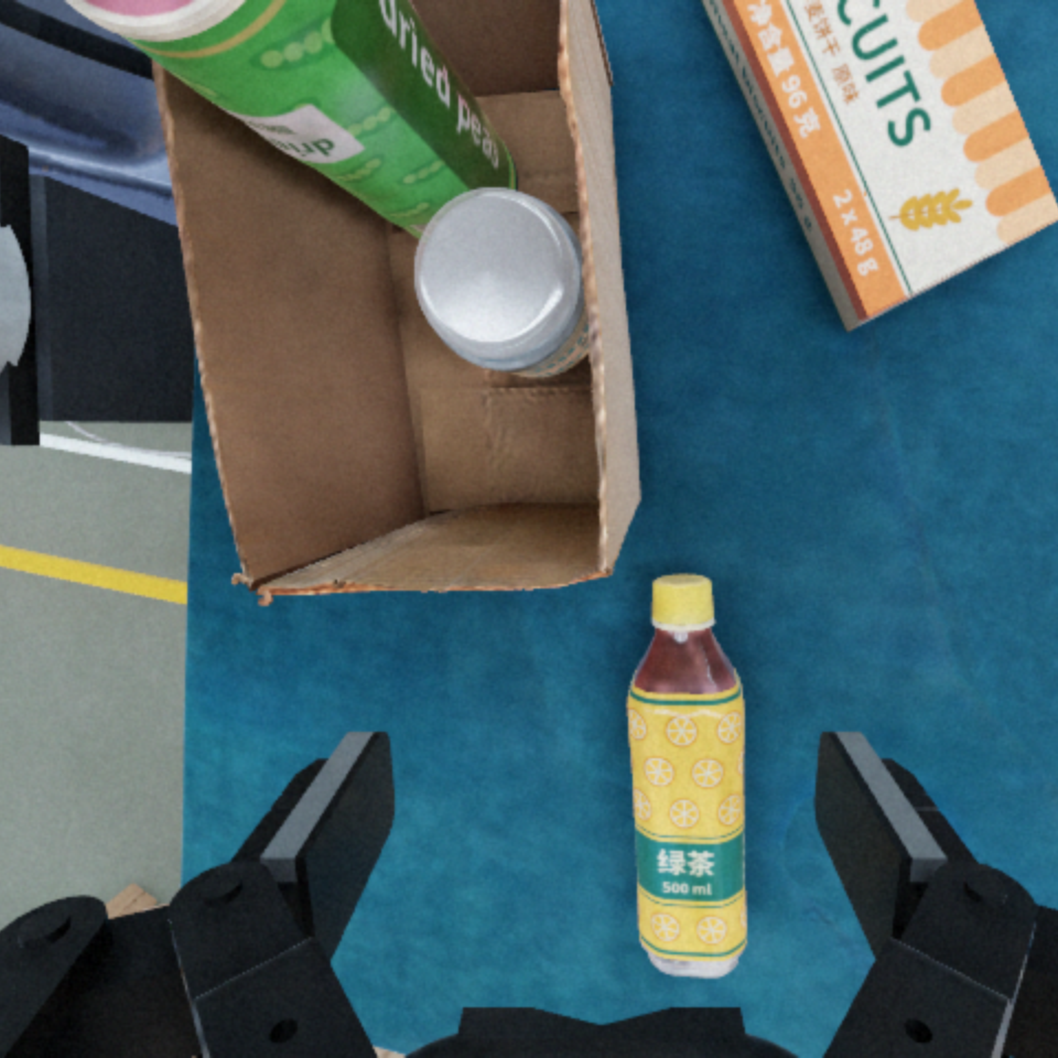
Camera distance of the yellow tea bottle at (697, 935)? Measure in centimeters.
It's about 33.7cm away.

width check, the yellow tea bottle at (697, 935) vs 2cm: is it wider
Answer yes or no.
yes

